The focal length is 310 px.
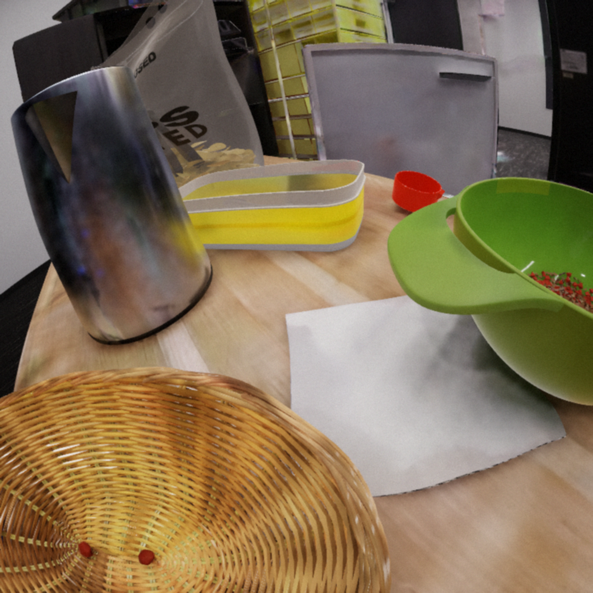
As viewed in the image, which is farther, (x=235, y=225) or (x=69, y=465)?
(x=235, y=225)

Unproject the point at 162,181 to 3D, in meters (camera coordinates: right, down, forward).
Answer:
(-0.109, -0.094, 0.221)

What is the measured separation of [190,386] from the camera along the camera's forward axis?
0.12 m

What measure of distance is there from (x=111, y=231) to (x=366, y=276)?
0.696ft

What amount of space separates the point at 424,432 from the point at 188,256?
0.23 metres

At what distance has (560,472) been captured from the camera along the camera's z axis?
0.10m

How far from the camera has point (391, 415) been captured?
15.4cm

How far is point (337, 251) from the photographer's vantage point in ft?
1.00

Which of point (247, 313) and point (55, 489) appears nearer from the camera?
point (55, 489)

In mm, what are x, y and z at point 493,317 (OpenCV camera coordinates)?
(92, 10, 121)

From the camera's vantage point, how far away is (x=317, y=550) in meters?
0.07

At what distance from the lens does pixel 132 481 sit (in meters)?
0.13

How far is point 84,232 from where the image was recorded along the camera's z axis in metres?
0.18

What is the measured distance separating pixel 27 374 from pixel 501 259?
39.6 cm

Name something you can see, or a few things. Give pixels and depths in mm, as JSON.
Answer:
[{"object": "red measuring cup", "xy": [425, 187], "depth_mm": 369}, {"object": "steel kettle", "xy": [140, 214], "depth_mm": 205}, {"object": "green bowl", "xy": [558, 215], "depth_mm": 185}, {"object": "wicker basket", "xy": [320, 556], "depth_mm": 68}, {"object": "yellow container", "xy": [267, 205], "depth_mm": 281}]

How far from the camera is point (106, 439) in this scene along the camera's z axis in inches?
5.28

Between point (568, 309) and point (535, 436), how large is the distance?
0.284ft

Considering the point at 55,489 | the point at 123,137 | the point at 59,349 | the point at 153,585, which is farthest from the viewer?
the point at 59,349
